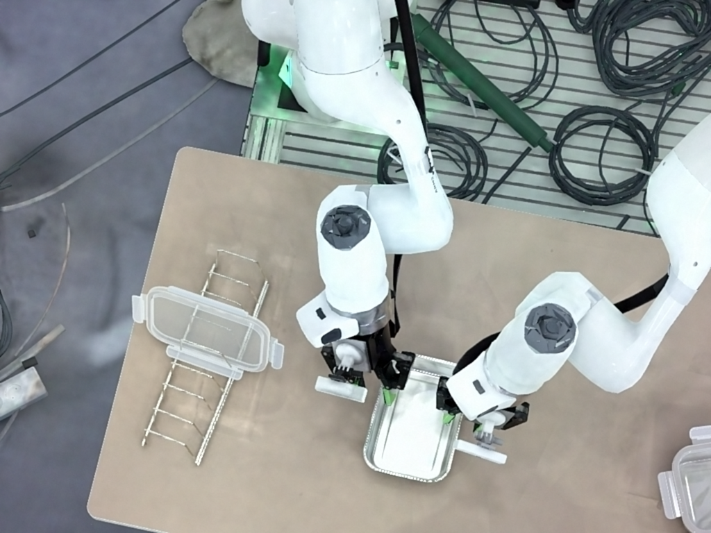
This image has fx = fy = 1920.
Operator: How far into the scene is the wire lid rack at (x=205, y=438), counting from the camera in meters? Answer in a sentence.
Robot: The camera is separated from the wire lid rack at (x=205, y=438) by 2.85 metres.
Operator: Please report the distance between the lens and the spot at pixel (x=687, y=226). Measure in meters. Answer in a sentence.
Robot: From the viewpoint of this photo, the spot at pixel (x=687, y=226) is 2.49 metres away.
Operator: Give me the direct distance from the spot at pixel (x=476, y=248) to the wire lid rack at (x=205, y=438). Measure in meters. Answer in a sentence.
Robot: Measured point to point, the spot at pixel (x=476, y=248) and the wire lid rack at (x=205, y=438) are 0.51 metres apart.
